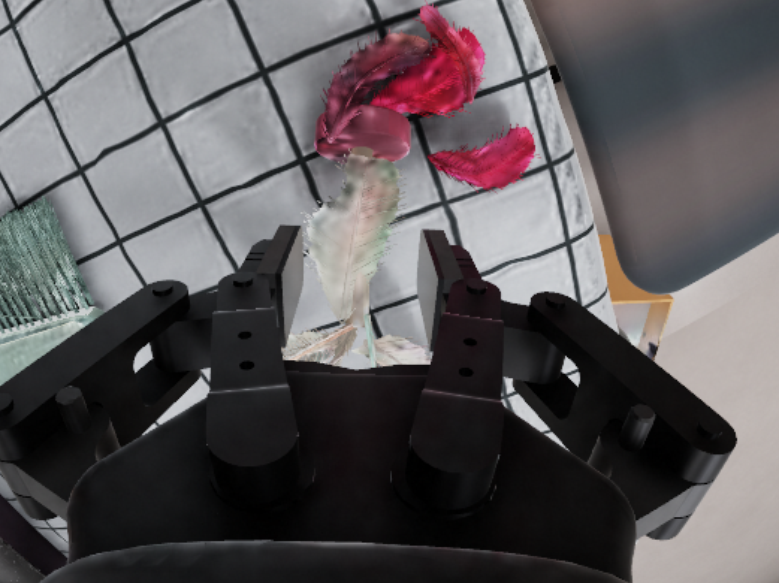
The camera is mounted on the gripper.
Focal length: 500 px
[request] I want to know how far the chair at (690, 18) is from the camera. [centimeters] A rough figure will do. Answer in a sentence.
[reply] The z-distance from the camera to the chair at (690, 18) is 37 cm.
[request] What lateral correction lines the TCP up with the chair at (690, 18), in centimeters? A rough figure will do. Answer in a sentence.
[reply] I need to move sideways to line up with the chair at (690, 18), and the move is 31 cm right.
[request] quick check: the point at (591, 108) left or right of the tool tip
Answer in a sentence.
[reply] Compared with the jaws, the point at (591, 108) is off to the right.
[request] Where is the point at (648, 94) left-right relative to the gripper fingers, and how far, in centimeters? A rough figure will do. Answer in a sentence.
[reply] The off-center distance of the point at (648, 94) from the gripper centerline is 27 cm right.
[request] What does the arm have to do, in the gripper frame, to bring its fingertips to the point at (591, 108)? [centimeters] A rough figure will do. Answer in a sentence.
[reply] Move the gripper 21 cm right, 2 cm up and 30 cm forward.
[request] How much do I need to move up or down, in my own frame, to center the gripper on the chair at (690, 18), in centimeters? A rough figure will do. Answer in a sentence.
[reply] From the hand camera's perspective, the chair at (690, 18) is offset from the gripper centerline by 12 cm up.
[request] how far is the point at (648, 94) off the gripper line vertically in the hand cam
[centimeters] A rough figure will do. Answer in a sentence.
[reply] To line the gripper up with the point at (648, 94) in its own frame, it must move 4 cm up.
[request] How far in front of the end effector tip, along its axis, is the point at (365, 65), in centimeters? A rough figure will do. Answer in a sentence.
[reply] The approach-axis offset between the TCP and the point at (365, 65) is 2 cm.
